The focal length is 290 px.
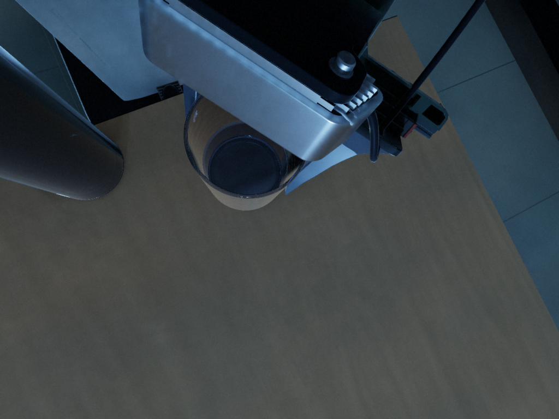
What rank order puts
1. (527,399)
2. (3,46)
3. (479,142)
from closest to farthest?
(527,399), (3,46), (479,142)

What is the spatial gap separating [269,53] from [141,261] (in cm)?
25.4

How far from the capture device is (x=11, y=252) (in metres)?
0.258

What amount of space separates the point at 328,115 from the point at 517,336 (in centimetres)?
38.5

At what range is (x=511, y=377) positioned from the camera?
312 millimetres

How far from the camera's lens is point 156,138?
289mm

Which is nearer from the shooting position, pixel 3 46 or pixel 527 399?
pixel 527 399

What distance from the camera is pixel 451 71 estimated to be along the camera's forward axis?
48.84 inches

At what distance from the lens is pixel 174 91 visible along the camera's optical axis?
853 mm

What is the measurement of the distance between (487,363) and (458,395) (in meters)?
0.047

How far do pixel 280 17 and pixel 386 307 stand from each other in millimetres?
294

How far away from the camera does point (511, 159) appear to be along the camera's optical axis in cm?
122.9

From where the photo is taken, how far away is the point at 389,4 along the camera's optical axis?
0.130m

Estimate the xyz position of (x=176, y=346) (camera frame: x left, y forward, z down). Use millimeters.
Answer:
(95, 268, 127)

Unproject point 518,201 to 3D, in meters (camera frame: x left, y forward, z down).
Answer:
(-0.997, 1.209, -0.035)

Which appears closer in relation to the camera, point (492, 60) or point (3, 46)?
point (3, 46)

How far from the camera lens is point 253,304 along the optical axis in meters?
0.283

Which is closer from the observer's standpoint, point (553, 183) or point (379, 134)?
point (379, 134)

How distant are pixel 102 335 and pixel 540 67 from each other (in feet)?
6.113

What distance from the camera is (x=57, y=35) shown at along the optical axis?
59.4cm

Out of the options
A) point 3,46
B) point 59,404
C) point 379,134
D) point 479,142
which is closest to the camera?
point 379,134

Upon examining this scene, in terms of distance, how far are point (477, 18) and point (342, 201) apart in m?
1.538

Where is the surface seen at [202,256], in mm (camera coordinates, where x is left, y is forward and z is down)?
(75, 281, 46)
